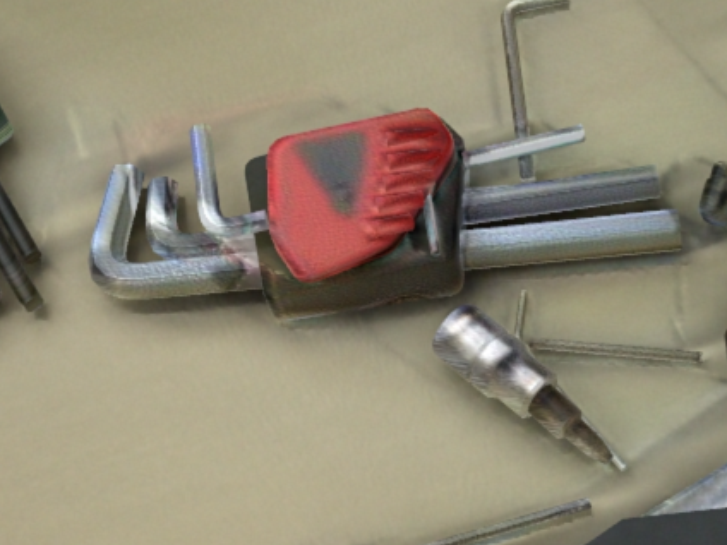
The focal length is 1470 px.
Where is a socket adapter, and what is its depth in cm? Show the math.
Position in the image: (479, 353)
Endpoints: (443, 322), (610, 450)
Apparent size = sqrt((610 - 443)^2 + (450 - 322)^2) = 210 px
Real size: about 5.6 cm
Depth = focal length * real size / apparent size = 1470 * 5.6 / 210 = 39.2 cm
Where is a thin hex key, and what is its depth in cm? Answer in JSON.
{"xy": [655, 353], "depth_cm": 40.1}
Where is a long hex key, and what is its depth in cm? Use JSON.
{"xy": [511, 48], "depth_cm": 46.9}
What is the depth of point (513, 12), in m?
0.478
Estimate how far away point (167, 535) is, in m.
0.408
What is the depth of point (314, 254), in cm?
41.6
